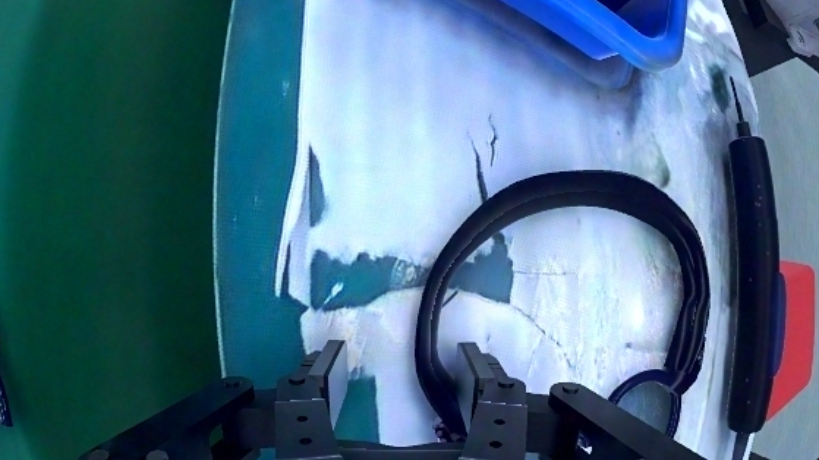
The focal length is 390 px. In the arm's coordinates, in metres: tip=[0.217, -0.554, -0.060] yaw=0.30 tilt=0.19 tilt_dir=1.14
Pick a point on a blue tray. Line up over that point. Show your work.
Blue tray: pixel (665, 2)
Going straight down, the gripper lands at: (398, 361)
Error right in the picture ≈ 0.124 m
Error up in the picture ≈ 0.170 m
Picture right, in the arm's axes = (cos(yaw), sin(yaw)) = (cos(0.30), sin(0.30)) = (0.955, 0.296)
Picture up, in the arm's axes = (-sin(yaw), cos(yaw)) = (-0.296, 0.955)
Move = error right * picture right + error up * picture up = 0.124 * (0.955, 0.296) + 0.170 * (-0.296, 0.955) = (0.068, 0.199) m
New position = tip + move = (0.217, -0.554) + (0.068, 0.199) = (0.285, -0.355) m
Distance to move = sqrt(0.068^2 + 0.199^2) = 0.210 m
Already lined up (within 0.02 m)? 0.210 >= 0.02, so no
